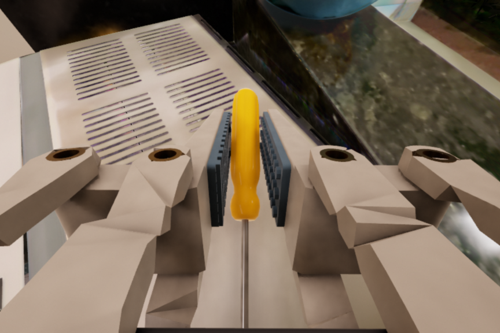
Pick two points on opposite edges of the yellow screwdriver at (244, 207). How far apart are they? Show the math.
Actual size ≈ 1.2 cm
Opposite edges: (230, 207), (260, 207)
Size in the image = 260 - 230 = 30 px
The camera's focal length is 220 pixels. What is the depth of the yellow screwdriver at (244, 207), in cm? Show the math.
Distance = focal length × actual size / size in the image = 220 × 1.2 / 30 = 8.8 cm
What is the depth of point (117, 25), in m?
0.608
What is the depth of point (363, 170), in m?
0.035
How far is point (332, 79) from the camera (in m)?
0.309
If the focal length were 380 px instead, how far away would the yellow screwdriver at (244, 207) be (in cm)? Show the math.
Distance = focal length × actual size / size in the image = 380 × 1.2 / 30 = 15.2 cm
